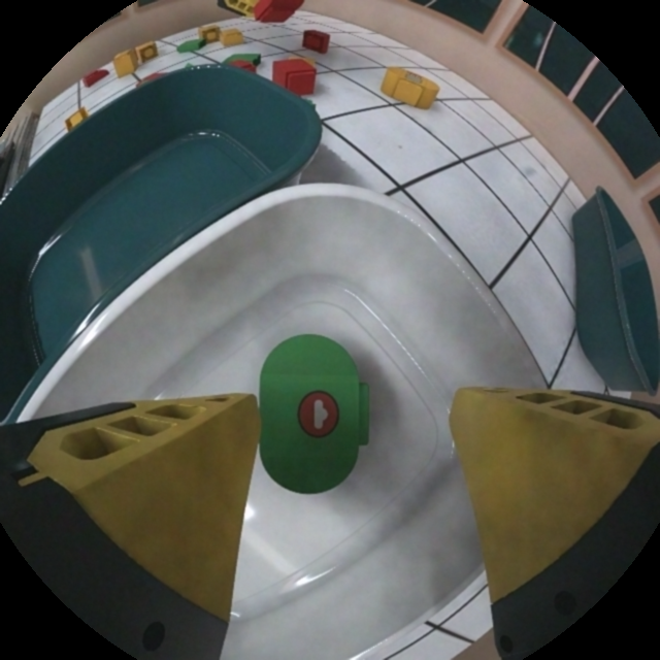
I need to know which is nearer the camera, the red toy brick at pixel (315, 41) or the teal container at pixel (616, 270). the teal container
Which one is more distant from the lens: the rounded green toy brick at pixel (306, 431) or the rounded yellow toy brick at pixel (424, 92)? the rounded yellow toy brick
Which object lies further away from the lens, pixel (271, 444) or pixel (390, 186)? pixel (390, 186)
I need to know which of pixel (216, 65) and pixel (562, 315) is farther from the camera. pixel (562, 315)
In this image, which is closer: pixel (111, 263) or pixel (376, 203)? pixel (376, 203)
